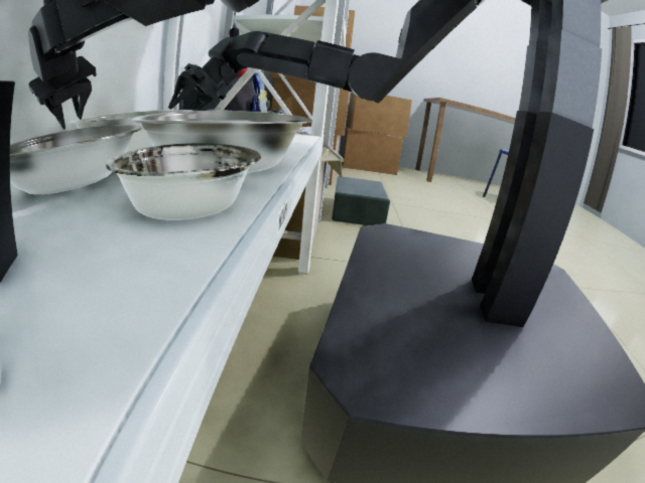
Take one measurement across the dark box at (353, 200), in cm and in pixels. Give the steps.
Physical size: about 25.7 cm
Opposite edges: (334, 198), (389, 205)
Size in the image = sqrt((389 - 334)^2 + (205 - 198)^2) = 55 px
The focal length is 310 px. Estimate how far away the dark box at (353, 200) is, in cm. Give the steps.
Distance = focal length * physical size / size in the image = 310 * 25.7 / 55 = 144.9 cm
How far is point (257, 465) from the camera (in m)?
0.43
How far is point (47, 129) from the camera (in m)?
0.41
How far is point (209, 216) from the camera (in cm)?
23.6
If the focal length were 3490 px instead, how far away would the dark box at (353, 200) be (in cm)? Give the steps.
Distance = focal length * physical size / size in the image = 3490 * 25.7 / 55 = 1630.8 cm
